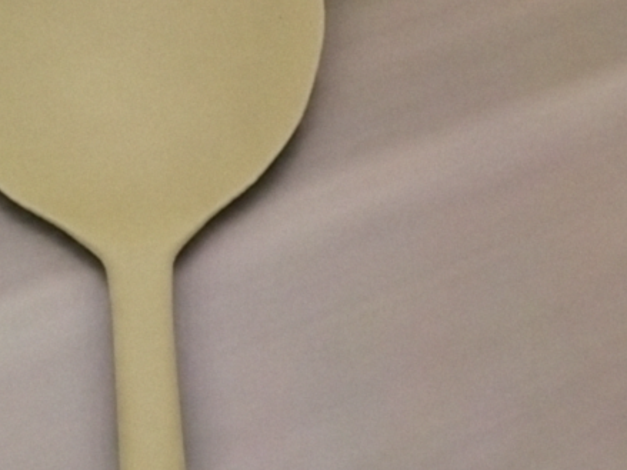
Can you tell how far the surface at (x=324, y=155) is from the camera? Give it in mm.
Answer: 146 mm
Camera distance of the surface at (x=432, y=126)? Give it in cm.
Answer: 14.8 cm
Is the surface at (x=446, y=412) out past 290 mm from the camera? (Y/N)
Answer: N
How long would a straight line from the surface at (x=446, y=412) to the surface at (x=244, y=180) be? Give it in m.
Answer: 0.031 m
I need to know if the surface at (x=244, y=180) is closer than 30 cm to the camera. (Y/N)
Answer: Y
